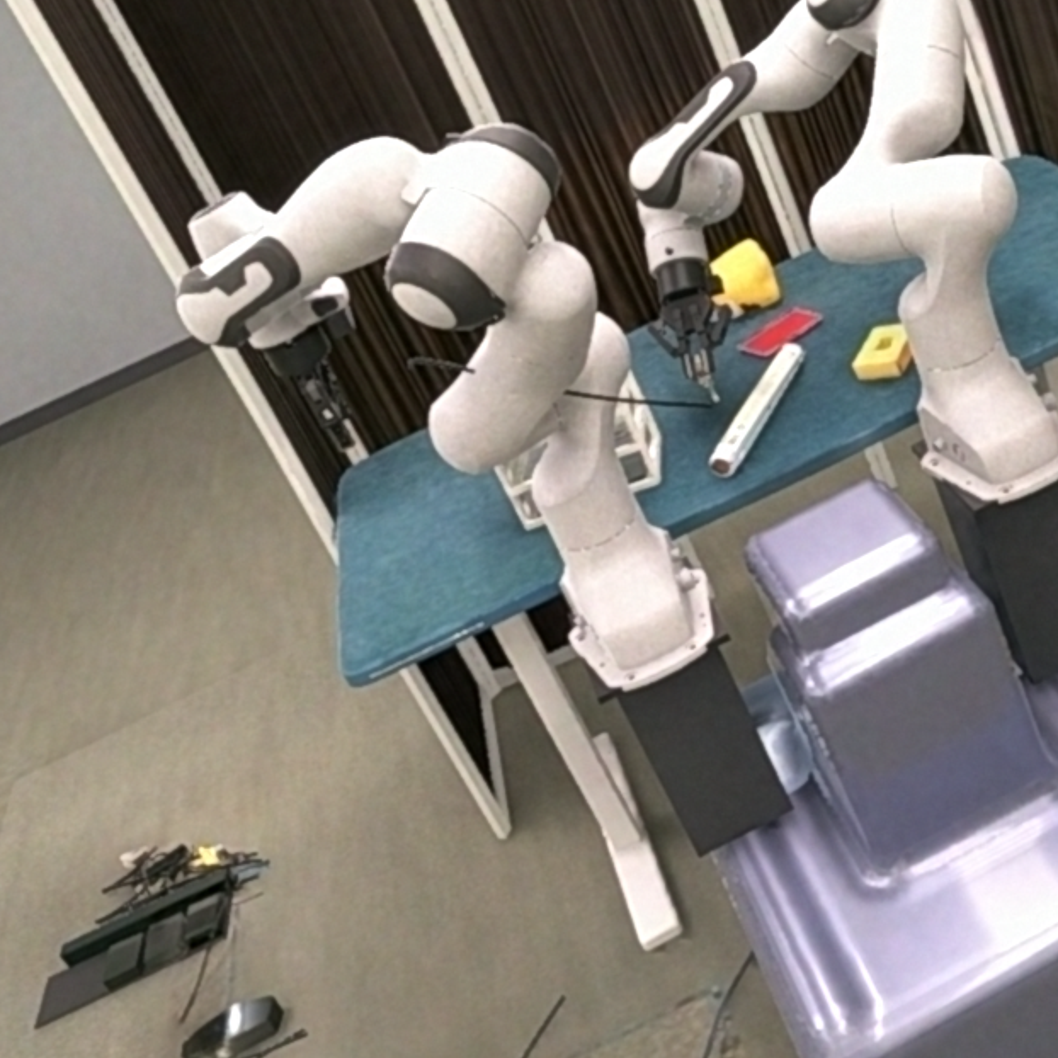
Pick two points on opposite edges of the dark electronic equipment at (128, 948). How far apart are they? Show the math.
Real size: about 39.4 cm
Opposite edges: (44, 989), (232, 899)
Size in the image = sqrt((232 - 44)^2 + (989 - 899)^2) = 208 px
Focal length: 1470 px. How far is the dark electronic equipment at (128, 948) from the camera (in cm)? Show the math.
Depth = focal length * real size / size in the image = 1470 * 39.4 / 208 = 278.5 cm
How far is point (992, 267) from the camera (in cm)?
234.6
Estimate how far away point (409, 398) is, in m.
2.916
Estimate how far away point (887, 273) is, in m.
2.478
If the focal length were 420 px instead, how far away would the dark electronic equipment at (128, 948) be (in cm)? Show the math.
Depth = focal length * real size / size in the image = 420 * 39.4 / 208 = 79.6 cm
